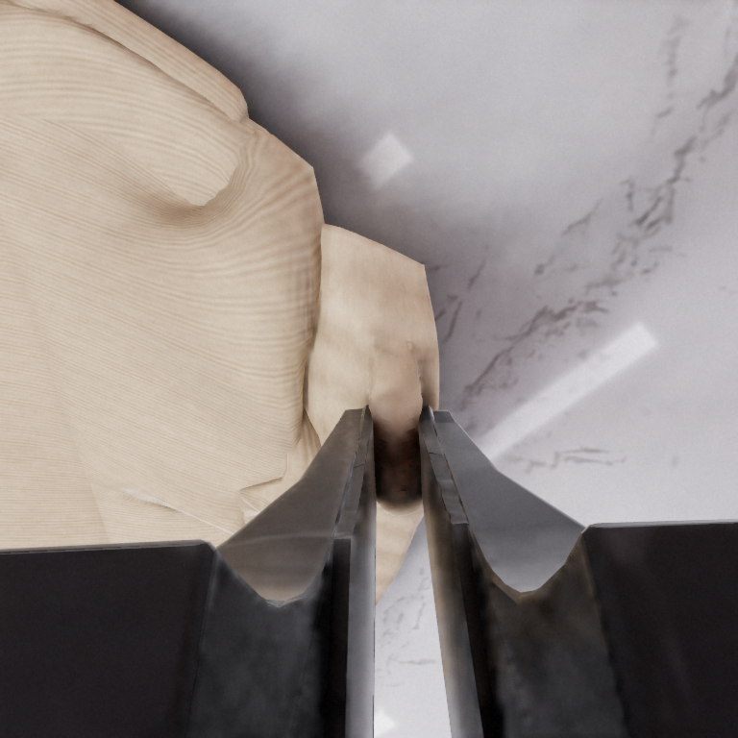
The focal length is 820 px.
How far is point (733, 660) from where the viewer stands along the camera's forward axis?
3.1 centimetres

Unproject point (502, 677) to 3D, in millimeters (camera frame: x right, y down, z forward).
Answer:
(11, 26, 70)

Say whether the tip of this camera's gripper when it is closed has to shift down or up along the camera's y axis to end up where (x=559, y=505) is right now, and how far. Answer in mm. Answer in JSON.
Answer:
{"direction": "down", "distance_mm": 30}

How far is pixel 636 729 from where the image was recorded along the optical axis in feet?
0.10

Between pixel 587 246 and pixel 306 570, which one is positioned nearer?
pixel 306 570

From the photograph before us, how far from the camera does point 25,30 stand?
0.15 meters

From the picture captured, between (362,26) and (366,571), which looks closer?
(366,571)

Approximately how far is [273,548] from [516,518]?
0.03 meters

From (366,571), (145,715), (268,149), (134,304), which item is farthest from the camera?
(134,304)

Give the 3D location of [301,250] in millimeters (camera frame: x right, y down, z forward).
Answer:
(-13, -22, 152)

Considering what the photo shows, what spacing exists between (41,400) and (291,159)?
0.09 m

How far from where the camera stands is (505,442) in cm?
21.0

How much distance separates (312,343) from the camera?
160 mm

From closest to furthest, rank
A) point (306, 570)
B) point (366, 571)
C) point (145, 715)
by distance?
1. point (145, 715)
2. point (306, 570)
3. point (366, 571)

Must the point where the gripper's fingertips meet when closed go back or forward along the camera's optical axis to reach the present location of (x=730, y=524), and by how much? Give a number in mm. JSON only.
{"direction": "back", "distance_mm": 110}

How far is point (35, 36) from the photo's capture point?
0.505 ft

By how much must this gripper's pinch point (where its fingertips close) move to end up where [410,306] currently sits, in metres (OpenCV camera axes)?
(0.003, -0.017, 0.003)

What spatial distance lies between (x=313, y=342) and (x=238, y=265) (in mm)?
21

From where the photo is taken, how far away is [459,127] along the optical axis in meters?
0.17

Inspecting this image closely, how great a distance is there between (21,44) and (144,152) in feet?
0.10

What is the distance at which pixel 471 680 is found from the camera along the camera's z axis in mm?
84

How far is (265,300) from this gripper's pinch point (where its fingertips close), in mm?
34

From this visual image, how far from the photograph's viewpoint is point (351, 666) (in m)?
0.09

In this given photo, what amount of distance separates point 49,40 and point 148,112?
0.87 inches

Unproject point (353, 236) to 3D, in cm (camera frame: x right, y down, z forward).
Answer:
(-0.3, -2.4, 15.0)

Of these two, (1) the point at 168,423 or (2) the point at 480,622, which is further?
(1) the point at 168,423
